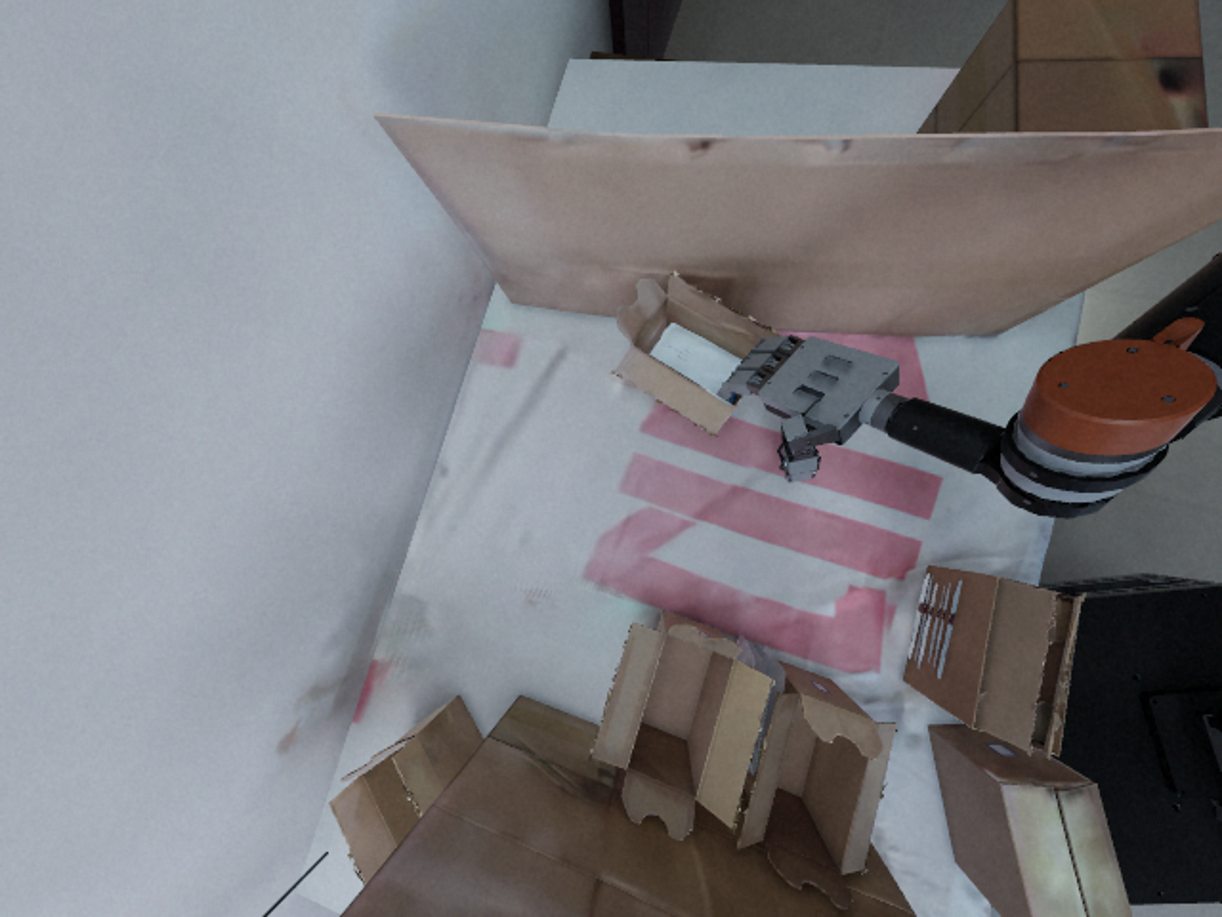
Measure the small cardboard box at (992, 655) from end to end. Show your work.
Real span ≈ 21.0 cm
Edges: (978, 729), (1007, 578)
Apparent span = √((1007 − 978)² + (729 − 578)²) = 154 px
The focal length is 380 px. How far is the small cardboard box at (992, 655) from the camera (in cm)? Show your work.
Distance = focal length × real span / apparent span = 380 × 21.0 / 154 = 51.8 cm
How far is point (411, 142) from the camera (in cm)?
45.6
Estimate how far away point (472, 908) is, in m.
0.360
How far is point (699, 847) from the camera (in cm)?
50.2
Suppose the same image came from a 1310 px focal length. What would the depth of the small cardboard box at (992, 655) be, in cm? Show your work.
Distance = focal length × real span / apparent span = 1310 × 21.0 / 154 = 178.6 cm
